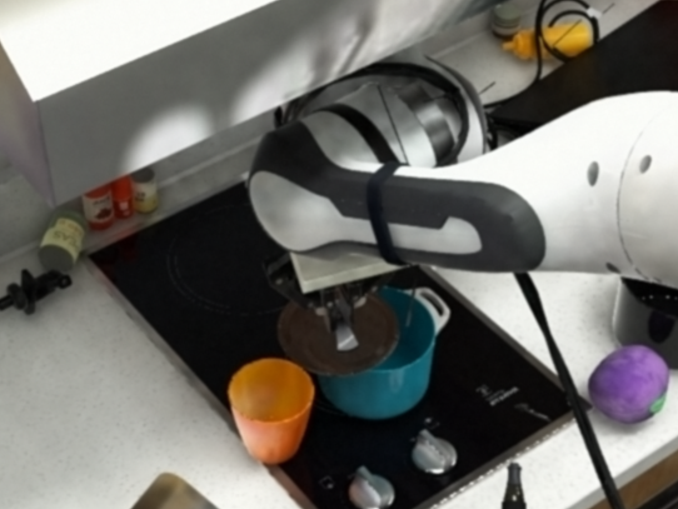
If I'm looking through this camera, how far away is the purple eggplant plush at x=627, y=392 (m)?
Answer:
1.29
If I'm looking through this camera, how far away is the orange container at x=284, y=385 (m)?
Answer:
1.29
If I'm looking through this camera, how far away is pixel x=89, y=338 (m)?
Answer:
1.40
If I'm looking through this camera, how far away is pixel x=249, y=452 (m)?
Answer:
1.28
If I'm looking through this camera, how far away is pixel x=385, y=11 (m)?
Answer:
0.78
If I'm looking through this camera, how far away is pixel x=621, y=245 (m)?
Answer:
0.78
